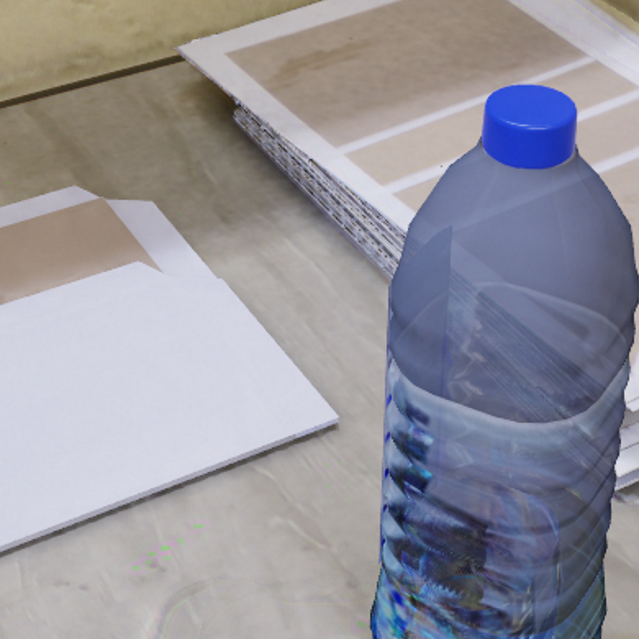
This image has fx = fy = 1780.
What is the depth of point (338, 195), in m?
0.990
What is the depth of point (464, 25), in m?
1.093
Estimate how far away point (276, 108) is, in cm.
100.6
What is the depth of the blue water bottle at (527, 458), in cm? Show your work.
True span ≈ 8.3 cm
Opposite edges: (383, 444), (615, 468)
Apparent span = √((615 - 383)² + (468 - 444)²) = 233 px
Depth = focal length × true span / apparent span = 1780 × 8.3 / 233 = 63.4 cm
